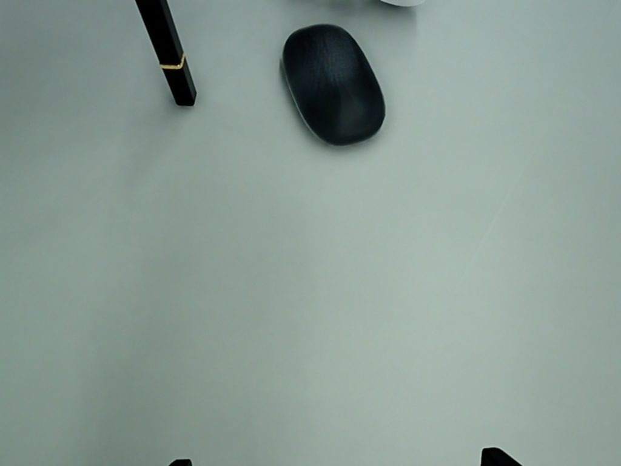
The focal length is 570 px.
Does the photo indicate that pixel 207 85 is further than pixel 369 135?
Yes

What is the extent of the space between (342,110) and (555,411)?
0.22 metres

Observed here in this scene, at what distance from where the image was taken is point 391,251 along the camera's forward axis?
0.36 meters

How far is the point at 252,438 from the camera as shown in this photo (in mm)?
313

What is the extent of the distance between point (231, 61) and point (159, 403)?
0.25 metres

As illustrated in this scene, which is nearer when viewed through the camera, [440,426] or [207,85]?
[440,426]

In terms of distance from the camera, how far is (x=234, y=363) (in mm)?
330

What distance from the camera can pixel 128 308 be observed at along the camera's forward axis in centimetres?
34.7

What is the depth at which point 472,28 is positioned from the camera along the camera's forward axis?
431 millimetres

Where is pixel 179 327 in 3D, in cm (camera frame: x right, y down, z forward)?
(-7.8, 5.6, 34.1)

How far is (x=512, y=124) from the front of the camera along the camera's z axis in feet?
1.29

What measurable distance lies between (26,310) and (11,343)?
2.1 centimetres

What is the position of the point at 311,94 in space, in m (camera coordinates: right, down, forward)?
(0.001, -0.092, 0.383)

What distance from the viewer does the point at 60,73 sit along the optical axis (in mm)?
426

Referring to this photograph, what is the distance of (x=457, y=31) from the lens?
431 mm

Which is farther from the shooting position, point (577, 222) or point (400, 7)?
point (400, 7)

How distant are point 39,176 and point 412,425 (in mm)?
290

